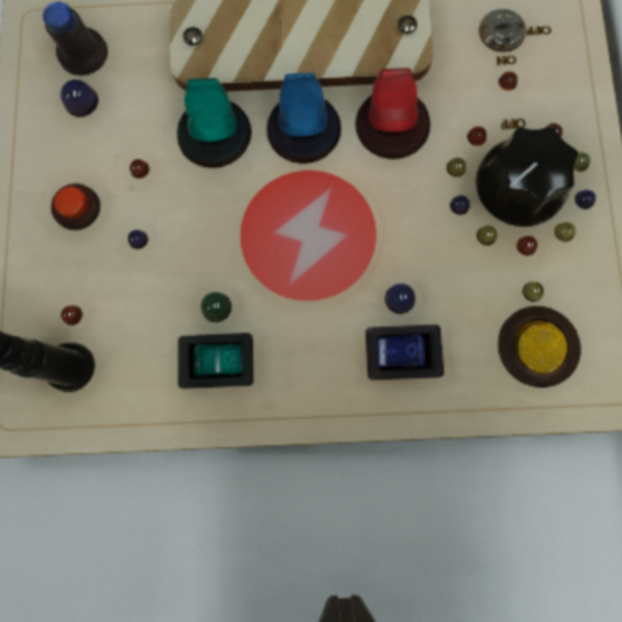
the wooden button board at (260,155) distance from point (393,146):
40 millimeters
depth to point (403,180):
181 millimeters
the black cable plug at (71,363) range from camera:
164 millimeters
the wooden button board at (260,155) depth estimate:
184 millimeters
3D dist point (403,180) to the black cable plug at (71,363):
108 millimeters
